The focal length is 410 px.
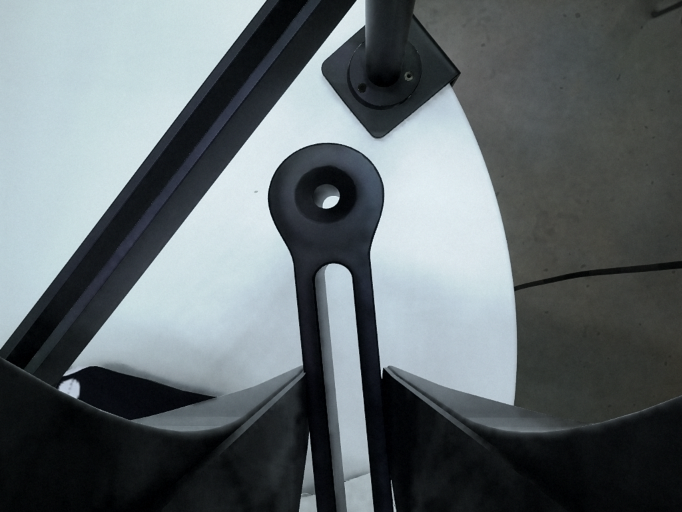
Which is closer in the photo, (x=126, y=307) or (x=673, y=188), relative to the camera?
(x=126, y=307)

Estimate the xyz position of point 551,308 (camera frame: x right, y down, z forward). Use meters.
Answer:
(0.514, 0.128, 1.008)

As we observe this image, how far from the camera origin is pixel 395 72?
29.6 cm

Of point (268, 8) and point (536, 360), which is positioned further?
point (536, 360)

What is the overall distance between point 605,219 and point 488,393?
86.4cm

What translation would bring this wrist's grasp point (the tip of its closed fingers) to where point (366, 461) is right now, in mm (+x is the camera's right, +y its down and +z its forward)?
(21, 136, 231)

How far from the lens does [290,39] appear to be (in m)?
0.143

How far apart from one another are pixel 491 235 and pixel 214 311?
23.4cm

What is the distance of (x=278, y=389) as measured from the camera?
0.219 ft

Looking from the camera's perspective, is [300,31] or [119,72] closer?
[300,31]

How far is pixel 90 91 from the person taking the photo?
34.6 cm

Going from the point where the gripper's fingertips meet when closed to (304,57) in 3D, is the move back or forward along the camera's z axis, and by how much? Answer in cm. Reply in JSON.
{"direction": "forward", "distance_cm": 5.1}

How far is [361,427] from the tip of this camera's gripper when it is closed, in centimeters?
25.5

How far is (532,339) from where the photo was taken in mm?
1013

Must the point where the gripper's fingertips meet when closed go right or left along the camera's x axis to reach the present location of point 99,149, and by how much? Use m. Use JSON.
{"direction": "left", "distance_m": 0.203}

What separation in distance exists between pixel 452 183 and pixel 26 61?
37.1cm

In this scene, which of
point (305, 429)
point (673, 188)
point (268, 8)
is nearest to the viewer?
point (305, 429)

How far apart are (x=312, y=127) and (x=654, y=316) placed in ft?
3.430

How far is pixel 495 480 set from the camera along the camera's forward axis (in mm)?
35

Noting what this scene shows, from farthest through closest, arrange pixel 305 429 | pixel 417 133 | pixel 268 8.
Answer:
pixel 417 133 → pixel 268 8 → pixel 305 429

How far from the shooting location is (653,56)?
97.7 centimetres

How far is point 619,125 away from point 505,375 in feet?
3.075

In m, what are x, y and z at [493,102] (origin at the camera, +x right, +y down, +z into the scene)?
(0.371, -0.374, 1.007)

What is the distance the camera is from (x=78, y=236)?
1.150 ft

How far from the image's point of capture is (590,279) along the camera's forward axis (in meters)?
1.000

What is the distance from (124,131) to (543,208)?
942 mm

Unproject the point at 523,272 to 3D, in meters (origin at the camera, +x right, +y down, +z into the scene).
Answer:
(0.446, 0.040, 1.011)
